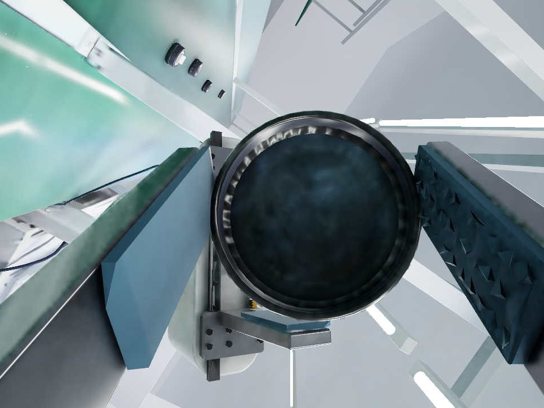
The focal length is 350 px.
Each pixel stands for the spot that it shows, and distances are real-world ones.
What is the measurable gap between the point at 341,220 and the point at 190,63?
43.93 inches

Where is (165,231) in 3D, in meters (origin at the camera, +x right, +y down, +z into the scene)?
(-0.019, 0.005, 0.062)

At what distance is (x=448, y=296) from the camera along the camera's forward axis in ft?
2.074

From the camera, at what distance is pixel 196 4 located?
0.811m

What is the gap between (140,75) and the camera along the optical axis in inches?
20.09

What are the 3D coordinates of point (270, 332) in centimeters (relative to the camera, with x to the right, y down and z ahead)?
(0.0, 5.4, 14.5)

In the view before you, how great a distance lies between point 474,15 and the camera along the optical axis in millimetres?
544

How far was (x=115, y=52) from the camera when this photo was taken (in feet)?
1.647

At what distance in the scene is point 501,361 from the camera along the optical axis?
2.158 feet

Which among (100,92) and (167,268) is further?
(100,92)

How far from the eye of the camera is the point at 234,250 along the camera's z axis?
0.098 meters

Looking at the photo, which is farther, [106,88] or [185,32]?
[185,32]

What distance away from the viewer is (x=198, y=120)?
53.0 cm

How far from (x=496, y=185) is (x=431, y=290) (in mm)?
641

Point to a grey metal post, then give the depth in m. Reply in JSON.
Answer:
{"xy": [94, 52], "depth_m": 0.499}

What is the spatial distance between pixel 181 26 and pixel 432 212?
0.869 m

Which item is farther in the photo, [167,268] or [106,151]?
[106,151]

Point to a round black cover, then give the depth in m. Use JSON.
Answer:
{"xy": [286, 200], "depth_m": 0.101}

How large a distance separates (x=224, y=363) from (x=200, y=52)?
1.081m
